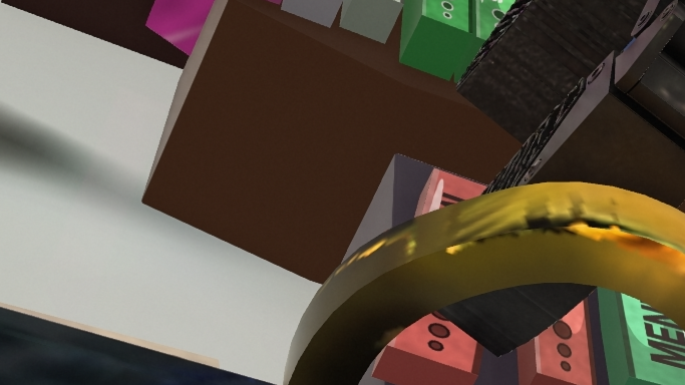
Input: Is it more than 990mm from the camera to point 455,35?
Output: no
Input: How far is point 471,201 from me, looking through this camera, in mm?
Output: 450mm
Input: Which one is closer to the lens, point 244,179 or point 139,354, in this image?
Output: point 139,354
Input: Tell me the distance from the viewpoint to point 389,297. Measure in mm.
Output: 443mm
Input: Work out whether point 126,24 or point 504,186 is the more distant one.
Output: point 126,24
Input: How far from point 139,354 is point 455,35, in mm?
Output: 249mm
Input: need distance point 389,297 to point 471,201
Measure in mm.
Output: 24mm
